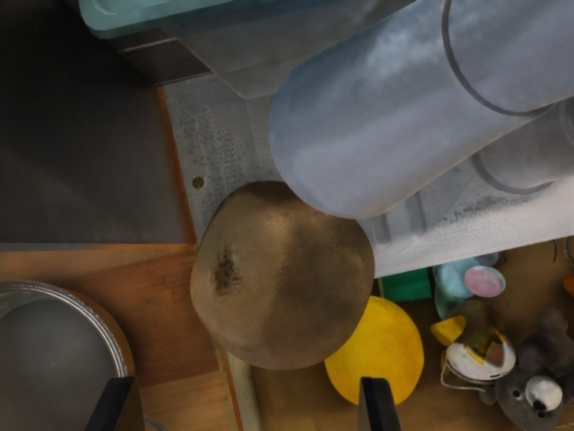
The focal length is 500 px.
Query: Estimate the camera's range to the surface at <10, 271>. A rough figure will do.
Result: Approx. 0.25 meters
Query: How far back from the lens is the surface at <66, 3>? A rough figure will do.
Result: Approx. 0.15 meters
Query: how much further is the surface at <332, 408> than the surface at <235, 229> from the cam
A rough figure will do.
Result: Approx. 0.14 meters
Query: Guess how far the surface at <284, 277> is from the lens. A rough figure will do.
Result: Approx. 0.17 meters
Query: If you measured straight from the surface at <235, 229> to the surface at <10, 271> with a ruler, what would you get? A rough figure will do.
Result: Approx. 0.13 meters
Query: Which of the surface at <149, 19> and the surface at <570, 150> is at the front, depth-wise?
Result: The surface at <149, 19>
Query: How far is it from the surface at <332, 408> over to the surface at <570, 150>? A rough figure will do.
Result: Approx. 0.23 meters
